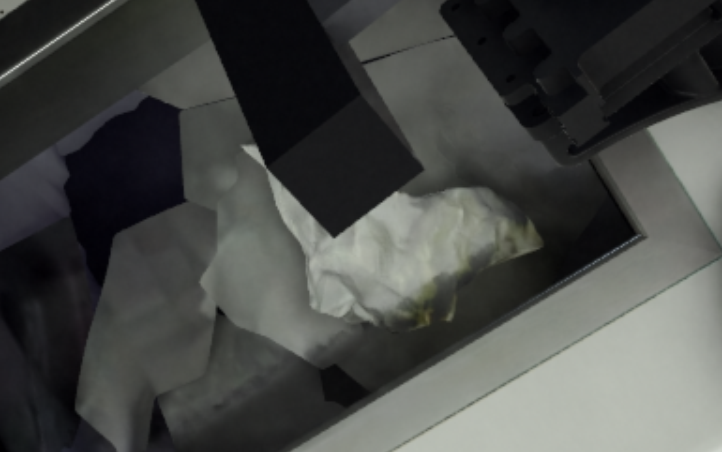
From where the picture was taken, pixel (499, 391) is about 434 mm away.
The depth of pixel (647, 434) is 424 mm.
From where the picture was taken, pixel (261, 128) is about 311 mm away.
Pixel (619, 32) has a depth from the camera of 315 mm.
Straight-line distance, pixel (619, 32) to pixel (587, 195): 370 mm.
Out of pixel (706, 372) and pixel (587, 195), the one further from the camera is pixel (587, 195).
Pixel (261, 128) and pixel (664, 351) are 169 mm apart.
From where the picture was taken, pixel (664, 351) is about 424 mm away.
